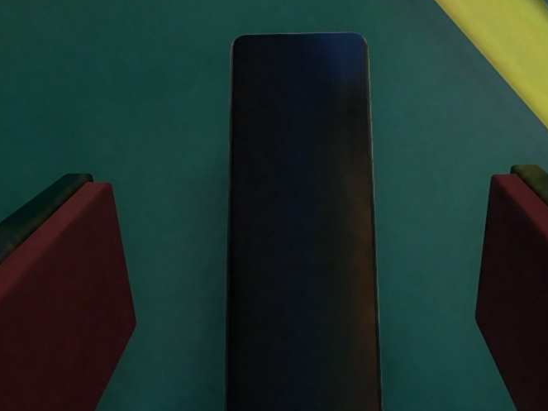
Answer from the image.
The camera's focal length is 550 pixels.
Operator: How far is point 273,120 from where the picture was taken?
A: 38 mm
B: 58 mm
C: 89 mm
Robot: C
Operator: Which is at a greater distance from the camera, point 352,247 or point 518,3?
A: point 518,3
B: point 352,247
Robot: A
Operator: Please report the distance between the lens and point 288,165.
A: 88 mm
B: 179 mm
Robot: A
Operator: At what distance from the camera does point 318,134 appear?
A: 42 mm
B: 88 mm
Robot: B
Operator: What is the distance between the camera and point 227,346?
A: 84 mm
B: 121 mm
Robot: A
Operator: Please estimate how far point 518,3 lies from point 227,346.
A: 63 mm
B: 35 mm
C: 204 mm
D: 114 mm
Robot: D
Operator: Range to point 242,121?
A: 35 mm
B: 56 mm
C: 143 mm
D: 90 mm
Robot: D
